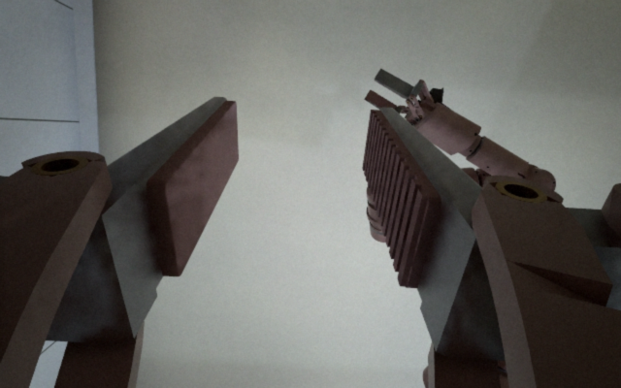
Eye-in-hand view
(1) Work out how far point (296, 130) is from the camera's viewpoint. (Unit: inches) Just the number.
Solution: 56.7
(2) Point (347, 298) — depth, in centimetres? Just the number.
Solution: 158.0
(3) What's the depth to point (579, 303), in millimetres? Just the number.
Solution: 27
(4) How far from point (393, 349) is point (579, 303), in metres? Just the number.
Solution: 1.802
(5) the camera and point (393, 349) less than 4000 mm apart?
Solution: yep
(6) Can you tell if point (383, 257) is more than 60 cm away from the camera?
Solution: yep
